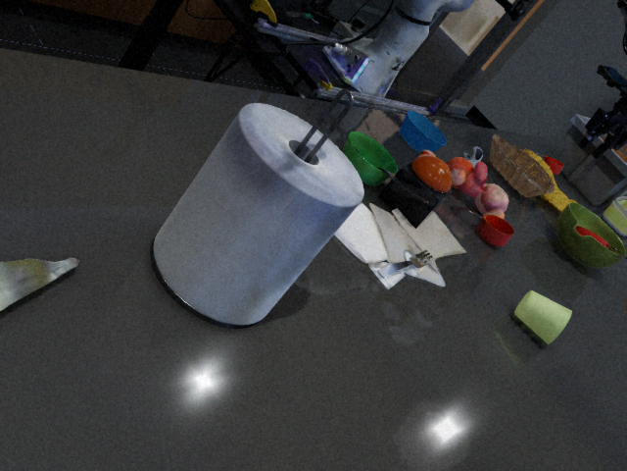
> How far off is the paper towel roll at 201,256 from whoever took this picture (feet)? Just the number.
2.7
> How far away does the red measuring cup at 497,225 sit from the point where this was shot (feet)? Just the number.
5.4
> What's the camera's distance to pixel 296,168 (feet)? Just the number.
2.6
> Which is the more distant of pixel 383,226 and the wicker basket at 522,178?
wicker basket at 522,178
